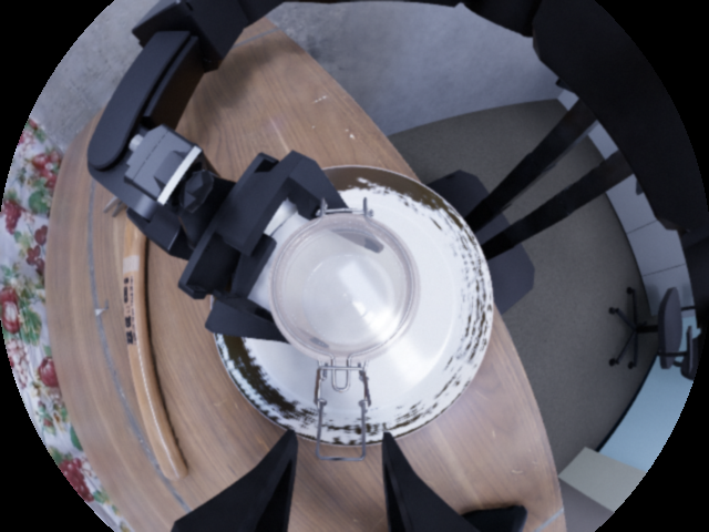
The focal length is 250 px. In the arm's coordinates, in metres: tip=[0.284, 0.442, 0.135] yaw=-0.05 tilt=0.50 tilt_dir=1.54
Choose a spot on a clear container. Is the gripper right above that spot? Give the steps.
Clear container: pixel (363, 275)
Spot straight below the gripper: (346, 385)
Gap right in the picture ≈ 0.012 m
Gap up in the picture ≈ 0.082 m
Picture right, in the arm's axes = (cos(yaw), sin(yaw)) = (cos(-0.05), sin(-0.05)) = (0.999, -0.050)
Picture up, in the arm's axes = (-sin(yaw), cos(yaw)) = (0.050, 0.999)
Move = gap right × picture right + gap up × picture up = 0.012 × (0.999, -0.050) + 0.082 × (0.050, 0.999) = (0.016, 0.081) m
New position = tip + move = (0.284, 0.442) + (0.016, 0.081) = (0.300, 0.523) m
Length of the move = √(0.016² + 0.081²) = 0.083 m
Lined up (within 0.02 m)? 0.083 ≥ 0.02, so no
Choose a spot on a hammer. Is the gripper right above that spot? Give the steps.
Hammer: pixel (145, 379)
Spot straight below the gripper: (346, 385)
Gap right in the picture ≈ -0.219 m
Gap up in the picture ≈ -0.022 m, ignoring height (the point only appears above the landing spot because of the viewpoint)
Picture right, in the arm's axes = (cos(yaw), sin(yaw)) = (cos(-0.05), sin(-0.05)) = (0.999, -0.050)
Picture up, in the arm's axes = (-sin(yaw), cos(yaw)) = (0.050, 0.999)
Move = gap right × picture right + gap up × picture up = -0.219 × (0.999, -0.050) + (-0.022) × (0.050, 0.999) = (-0.220, -0.011) m
New position = tip + move = (0.284, 0.442) + (-0.220, -0.011) = (0.064, 0.431) m
Length of the move = √((-0.220)² + (-0.011)²) = 0.220 m
Lined up (within 0.02 m)? 0.220 ≥ 0.02, so no
